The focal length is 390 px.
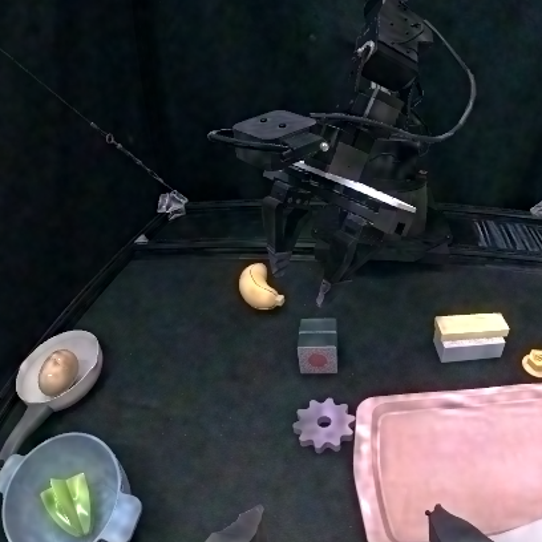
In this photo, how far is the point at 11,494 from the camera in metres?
0.245

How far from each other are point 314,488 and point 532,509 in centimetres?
17.6

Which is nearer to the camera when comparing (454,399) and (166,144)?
(454,399)

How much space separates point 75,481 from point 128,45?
26.93 inches

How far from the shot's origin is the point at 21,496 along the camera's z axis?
25.5cm

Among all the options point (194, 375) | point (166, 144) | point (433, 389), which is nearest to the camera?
point (433, 389)

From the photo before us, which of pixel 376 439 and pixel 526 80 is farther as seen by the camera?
pixel 526 80

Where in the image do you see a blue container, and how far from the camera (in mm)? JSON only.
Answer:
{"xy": [44, 462], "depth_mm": 284}

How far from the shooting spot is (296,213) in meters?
0.395

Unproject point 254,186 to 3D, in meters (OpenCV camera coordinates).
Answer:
(-0.037, -0.173, 0.800)

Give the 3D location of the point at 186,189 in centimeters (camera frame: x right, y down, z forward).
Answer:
(-17.8, -17.1, 80.2)

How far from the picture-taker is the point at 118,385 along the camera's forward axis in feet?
1.324

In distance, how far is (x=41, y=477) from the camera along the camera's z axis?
0.279m

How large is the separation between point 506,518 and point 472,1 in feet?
2.345

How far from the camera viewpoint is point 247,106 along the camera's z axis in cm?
68.1

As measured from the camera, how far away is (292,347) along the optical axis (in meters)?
0.417

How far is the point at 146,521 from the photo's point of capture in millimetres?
263

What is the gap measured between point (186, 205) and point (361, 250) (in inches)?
21.08
